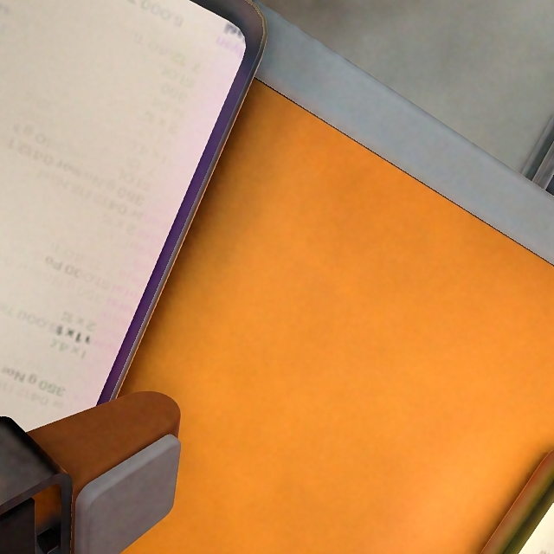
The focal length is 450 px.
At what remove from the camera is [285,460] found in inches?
6.38

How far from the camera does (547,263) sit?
160mm

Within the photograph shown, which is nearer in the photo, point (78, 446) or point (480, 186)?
point (78, 446)

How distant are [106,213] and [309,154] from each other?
66 millimetres

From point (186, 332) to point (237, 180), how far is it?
2.11 inches

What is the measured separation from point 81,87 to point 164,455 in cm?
9.3

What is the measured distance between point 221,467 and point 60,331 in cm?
7.5

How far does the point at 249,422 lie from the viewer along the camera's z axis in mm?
158

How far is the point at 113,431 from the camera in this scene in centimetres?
9.5

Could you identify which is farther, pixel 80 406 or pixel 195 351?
pixel 195 351

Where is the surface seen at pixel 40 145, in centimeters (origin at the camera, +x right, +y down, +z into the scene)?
(-6.2, -3.4, 11.6)

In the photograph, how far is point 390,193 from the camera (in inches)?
5.90

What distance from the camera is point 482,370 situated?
0.538ft

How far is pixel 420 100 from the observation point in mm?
984

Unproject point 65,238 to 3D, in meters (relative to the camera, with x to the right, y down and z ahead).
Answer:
(-0.057, -0.010, 0.121)

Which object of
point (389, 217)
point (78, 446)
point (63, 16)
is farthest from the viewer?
point (389, 217)

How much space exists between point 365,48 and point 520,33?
0.350 meters

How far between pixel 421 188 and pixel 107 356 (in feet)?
0.370

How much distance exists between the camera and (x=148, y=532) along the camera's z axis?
16.1cm

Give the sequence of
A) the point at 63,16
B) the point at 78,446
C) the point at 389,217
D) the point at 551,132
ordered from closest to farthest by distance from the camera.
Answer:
the point at 78,446 → the point at 63,16 → the point at 389,217 → the point at 551,132

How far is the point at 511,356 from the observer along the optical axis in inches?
6.46

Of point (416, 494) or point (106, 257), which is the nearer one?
point (106, 257)

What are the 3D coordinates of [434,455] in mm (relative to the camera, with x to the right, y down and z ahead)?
(59, 67, 168)
